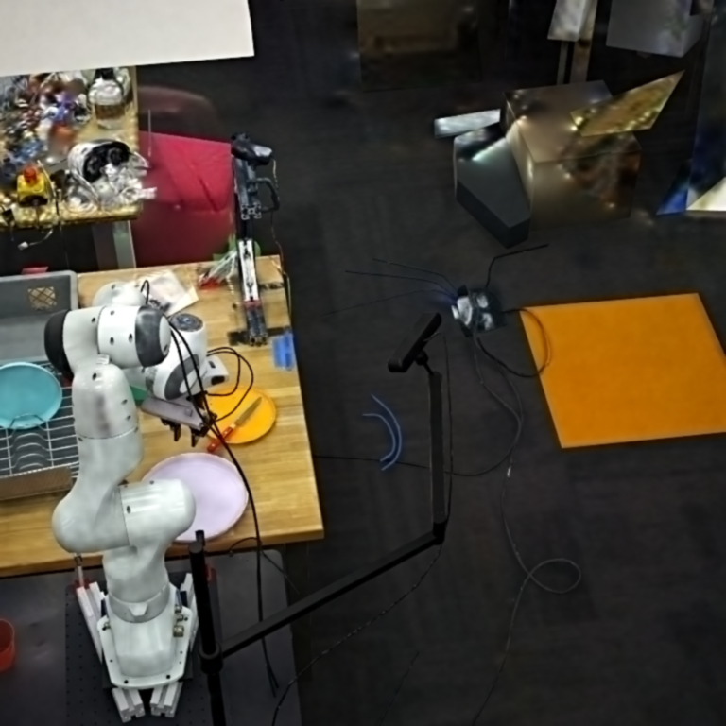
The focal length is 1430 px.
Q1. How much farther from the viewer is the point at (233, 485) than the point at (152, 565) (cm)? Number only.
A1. 57

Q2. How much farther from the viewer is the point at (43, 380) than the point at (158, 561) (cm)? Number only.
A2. 58

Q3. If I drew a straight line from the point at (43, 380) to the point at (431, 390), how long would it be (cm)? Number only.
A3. 96

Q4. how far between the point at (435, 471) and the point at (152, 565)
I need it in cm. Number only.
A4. 54

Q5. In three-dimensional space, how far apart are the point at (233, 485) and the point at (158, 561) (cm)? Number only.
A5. 57

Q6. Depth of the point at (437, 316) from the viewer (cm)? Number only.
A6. 277

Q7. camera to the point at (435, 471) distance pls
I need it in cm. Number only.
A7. 261

